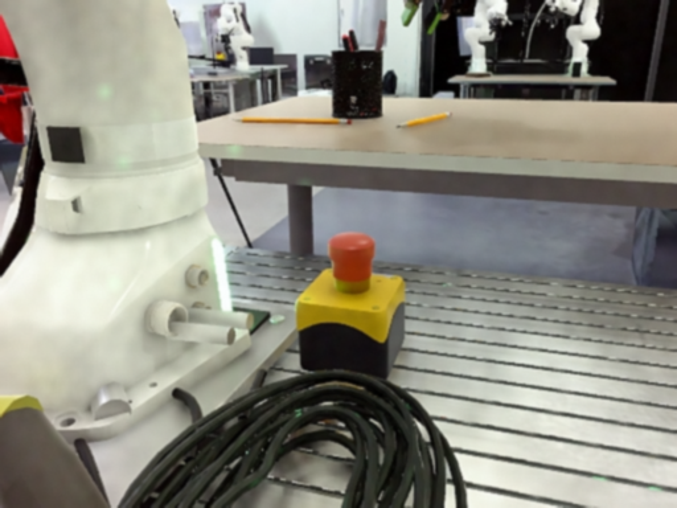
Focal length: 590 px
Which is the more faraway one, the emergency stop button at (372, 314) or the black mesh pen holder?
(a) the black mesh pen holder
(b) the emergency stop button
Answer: a
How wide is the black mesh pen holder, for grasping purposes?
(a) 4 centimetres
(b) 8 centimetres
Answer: b
